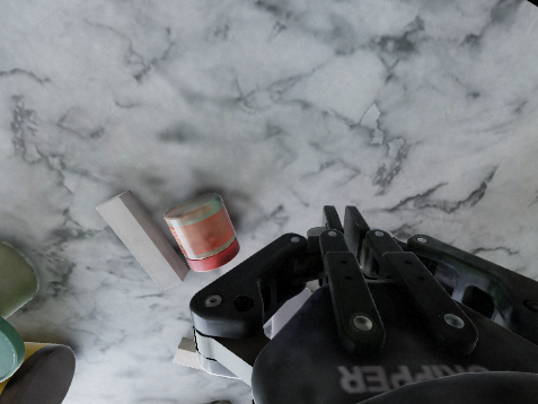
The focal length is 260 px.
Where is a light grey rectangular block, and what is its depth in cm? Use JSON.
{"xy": [152, 249], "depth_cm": 22.7}
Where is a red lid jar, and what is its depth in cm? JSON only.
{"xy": [203, 234], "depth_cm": 19.4}
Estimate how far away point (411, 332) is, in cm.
7.4
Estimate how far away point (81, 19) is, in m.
0.178
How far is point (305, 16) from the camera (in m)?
0.183
